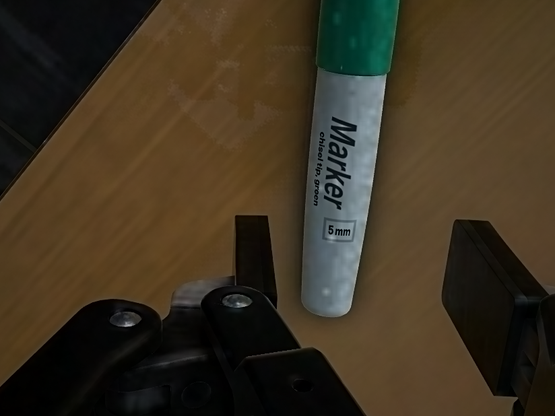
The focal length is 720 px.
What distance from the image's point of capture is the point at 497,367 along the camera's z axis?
0.139 meters

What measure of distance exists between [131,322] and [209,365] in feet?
0.049

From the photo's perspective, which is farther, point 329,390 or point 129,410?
point 129,410

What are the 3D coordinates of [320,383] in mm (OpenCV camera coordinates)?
(6, 23, 93)

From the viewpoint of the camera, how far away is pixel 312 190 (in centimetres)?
23.7

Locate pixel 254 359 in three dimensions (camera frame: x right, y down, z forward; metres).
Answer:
(-0.003, 0.021, 0.097)

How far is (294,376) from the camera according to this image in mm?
94

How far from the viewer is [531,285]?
138 mm

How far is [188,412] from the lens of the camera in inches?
4.65

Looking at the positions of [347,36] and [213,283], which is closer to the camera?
[213,283]

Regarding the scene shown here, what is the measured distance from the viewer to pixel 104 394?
12.1cm

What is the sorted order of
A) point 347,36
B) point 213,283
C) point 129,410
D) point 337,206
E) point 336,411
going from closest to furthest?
point 336,411 → point 129,410 → point 213,283 → point 347,36 → point 337,206

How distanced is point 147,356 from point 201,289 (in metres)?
0.027

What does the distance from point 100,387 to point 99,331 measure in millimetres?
11

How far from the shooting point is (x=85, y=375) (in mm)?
98

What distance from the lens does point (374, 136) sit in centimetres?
22.7

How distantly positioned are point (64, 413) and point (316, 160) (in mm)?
153

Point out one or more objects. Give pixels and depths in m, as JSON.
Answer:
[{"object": "green marker", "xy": [357, 99], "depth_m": 0.221}]
